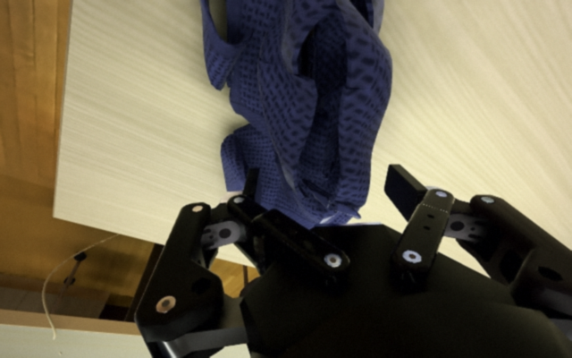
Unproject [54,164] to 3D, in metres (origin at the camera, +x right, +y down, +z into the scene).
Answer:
(-1.056, -0.067, 1.072)

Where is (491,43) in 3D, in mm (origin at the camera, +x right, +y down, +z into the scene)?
(143, -94, 164)

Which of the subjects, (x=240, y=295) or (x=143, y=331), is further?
(x=240, y=295)

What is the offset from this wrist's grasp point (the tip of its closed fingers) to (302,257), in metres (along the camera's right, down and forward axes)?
(-0.020, 0.032, -0.095)

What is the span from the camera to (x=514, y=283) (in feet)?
0.255

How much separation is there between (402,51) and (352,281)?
16.2 cm

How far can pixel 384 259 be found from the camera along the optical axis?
3.27 inches

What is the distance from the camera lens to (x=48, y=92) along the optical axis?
2.803 feet

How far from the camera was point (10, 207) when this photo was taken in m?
1.247

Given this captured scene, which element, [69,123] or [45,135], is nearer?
[69,123]

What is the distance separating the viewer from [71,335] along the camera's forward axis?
1.807 feet

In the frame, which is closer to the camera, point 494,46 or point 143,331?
point 143,331

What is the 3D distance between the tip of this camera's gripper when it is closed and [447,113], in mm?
125

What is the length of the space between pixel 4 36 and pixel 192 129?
3.415 ft

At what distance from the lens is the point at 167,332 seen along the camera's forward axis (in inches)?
2.51

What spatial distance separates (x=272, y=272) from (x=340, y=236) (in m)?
0.032

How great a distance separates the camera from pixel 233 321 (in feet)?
0.231

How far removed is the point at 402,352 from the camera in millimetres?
36

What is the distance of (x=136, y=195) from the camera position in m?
0.243

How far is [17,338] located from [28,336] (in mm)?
30

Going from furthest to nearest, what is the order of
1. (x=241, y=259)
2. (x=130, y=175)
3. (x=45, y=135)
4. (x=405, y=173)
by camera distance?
(x=45, y=135)
(x=241, y=259)
(x=130, y=175)
(x=405, y=173)

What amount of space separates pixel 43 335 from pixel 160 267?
0.764 m

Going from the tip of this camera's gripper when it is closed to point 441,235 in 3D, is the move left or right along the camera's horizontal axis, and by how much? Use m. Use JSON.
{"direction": "right", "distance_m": 0.031}

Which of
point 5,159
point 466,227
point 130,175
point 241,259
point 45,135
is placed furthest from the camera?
point 5,159

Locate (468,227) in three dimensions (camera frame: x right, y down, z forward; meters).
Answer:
(0.087, 0.023, 0.113)

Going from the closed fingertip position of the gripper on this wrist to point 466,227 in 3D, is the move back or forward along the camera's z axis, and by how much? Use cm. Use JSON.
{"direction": "back", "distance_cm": 5.9}

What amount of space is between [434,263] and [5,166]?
5.423 feet
